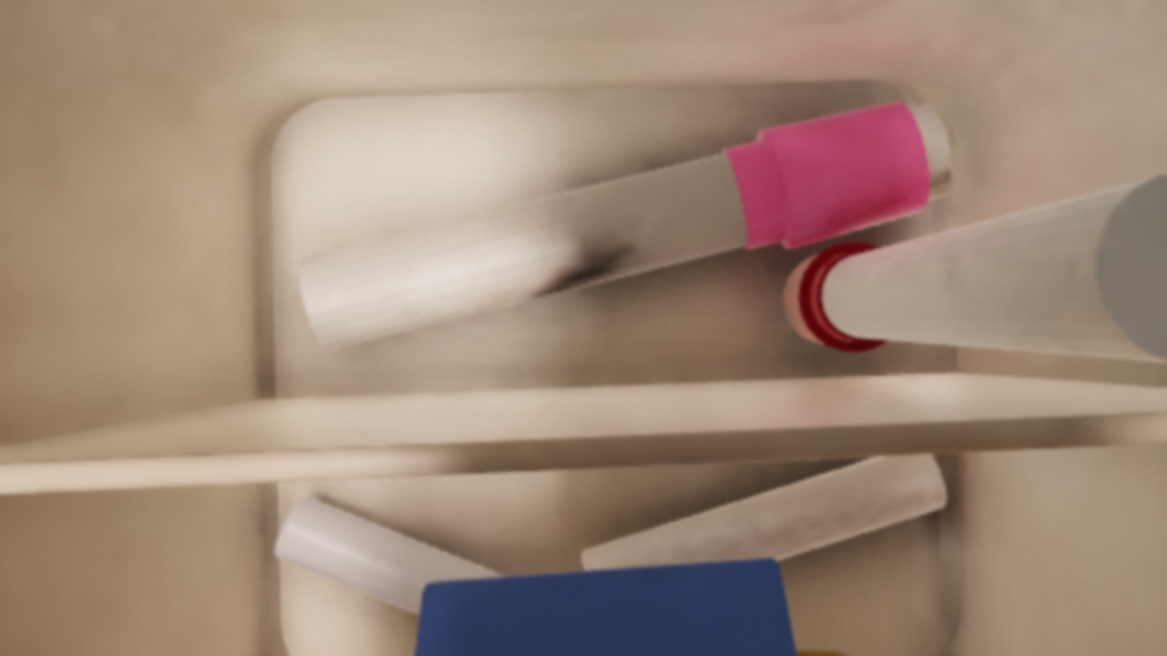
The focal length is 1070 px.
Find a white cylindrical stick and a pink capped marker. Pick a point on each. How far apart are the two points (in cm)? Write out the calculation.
White cylindrical stick: at (368, 570), depth ≈ 16.2 cm
Pink capped marker: at (545, 238), depth ≈ 15.6 cm
Gap in the image plane ≈ 5.7 cm
Depth gap = 16.2 - 15.6 = 0.6 cm
Distance = √(gap in the image plane² + depth gap²) = √(5.7² + 0.6²) = 5.7 cm
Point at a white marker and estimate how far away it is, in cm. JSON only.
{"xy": [1019, 279], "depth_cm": 7.7}
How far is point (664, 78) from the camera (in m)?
0.17
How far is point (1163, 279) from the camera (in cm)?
6.5
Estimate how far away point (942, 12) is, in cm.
13.6
